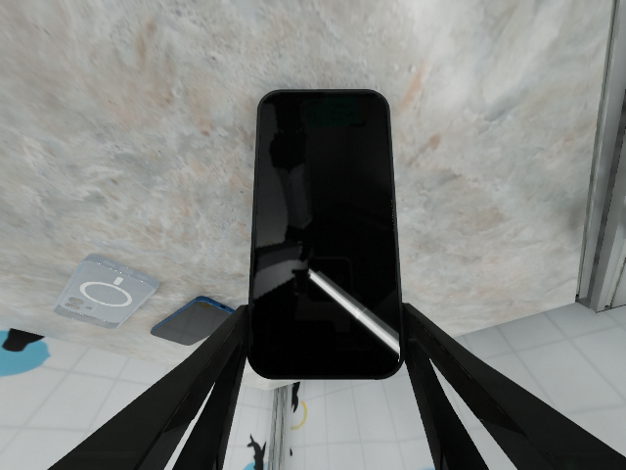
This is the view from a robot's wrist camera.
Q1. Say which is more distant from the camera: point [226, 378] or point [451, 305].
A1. point [451, 305]

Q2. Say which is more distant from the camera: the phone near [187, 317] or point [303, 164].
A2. phone near [187, 317]

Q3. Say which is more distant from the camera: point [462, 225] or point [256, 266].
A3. point [462, 225]

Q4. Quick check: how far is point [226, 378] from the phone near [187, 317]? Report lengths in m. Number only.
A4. 0.264

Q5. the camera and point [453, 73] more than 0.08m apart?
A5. yes

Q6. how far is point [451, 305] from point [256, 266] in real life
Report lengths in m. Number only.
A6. 0.339

